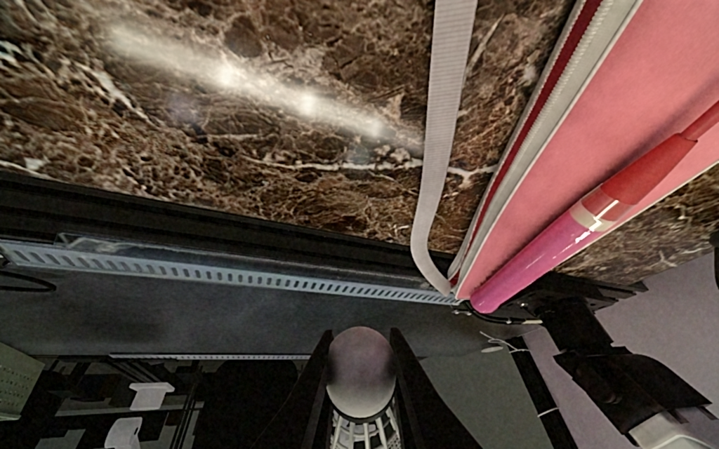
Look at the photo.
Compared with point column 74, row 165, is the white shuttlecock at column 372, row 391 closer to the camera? Yes
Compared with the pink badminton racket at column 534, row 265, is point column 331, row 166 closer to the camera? Yes
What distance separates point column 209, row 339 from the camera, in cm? 43.4 cm
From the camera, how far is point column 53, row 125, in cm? 13.6 cm
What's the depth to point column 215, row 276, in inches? 10.6 in
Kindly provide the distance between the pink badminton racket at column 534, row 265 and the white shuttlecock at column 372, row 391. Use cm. 19.5 cm
